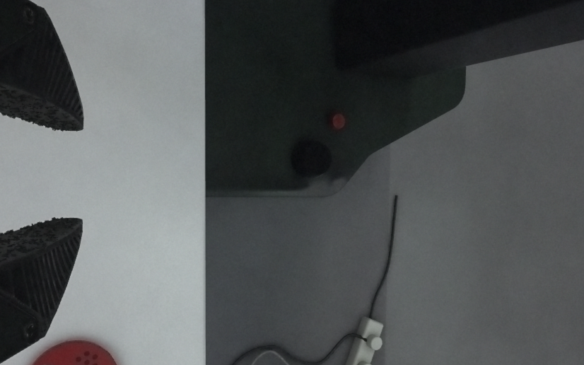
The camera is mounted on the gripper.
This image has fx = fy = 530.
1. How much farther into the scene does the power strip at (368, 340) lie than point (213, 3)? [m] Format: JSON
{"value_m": 0.48}
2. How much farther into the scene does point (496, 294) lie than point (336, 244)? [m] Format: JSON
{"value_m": 0.26}
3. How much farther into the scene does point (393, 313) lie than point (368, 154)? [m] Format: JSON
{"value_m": 0.43}
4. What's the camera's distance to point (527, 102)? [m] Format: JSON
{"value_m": 1.63}
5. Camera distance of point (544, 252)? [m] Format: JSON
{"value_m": 1.68}
